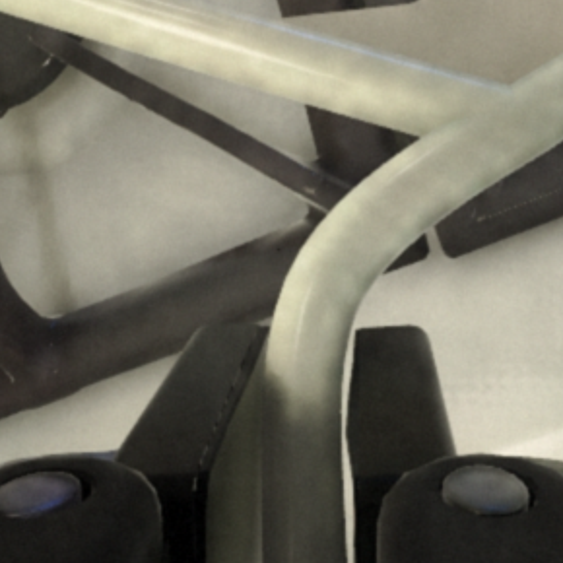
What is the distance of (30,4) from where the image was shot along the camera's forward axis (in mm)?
106

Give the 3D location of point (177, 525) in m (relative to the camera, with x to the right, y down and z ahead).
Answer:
(-0.006, 0.015, 0.067)

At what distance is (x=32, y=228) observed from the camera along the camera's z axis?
33.4 centimetres

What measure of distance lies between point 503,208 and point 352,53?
0.15 m

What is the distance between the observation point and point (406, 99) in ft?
0.32

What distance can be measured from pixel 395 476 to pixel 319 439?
0.075 ft

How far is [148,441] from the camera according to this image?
0.07 meters

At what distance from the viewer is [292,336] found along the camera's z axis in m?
0.09

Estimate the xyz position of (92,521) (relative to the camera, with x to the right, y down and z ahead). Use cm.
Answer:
(-0.9, 1.2, 5.5)

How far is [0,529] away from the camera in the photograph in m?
0.06

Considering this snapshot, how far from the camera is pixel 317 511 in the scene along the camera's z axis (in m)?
0.09

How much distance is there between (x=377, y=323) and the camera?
0.26 metres

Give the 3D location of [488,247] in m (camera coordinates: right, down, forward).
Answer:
(0.051, -0.008, 0.256)

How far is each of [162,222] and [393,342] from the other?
9.00 inches

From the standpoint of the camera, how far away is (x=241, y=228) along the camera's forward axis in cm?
30.4
